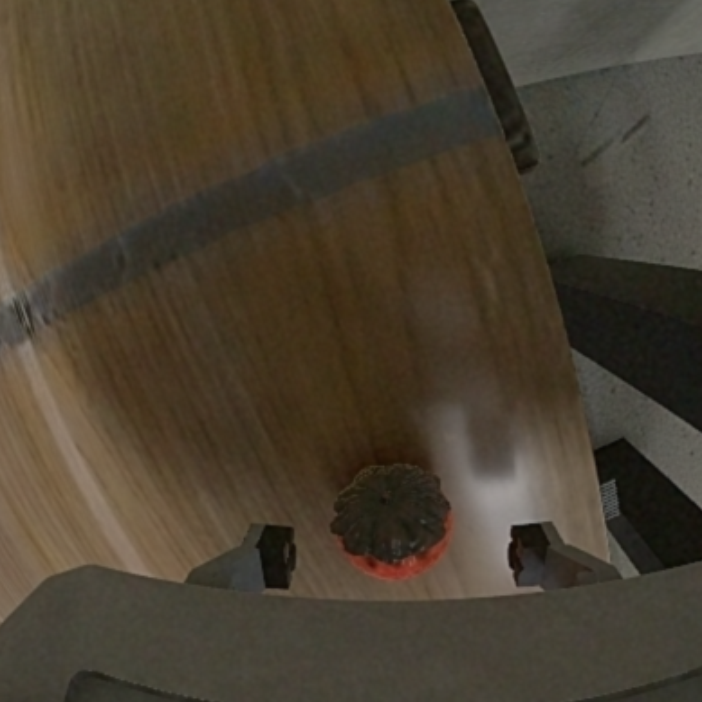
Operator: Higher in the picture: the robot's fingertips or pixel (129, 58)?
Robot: pixel (129, 58)
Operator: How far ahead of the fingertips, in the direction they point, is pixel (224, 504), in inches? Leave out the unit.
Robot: 1.0
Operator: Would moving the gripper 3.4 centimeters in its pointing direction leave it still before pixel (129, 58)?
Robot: no
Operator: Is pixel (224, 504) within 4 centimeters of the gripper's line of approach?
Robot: no
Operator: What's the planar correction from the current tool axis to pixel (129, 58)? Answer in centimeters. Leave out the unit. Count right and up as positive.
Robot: -10.8, 18.2
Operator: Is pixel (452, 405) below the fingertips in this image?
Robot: no
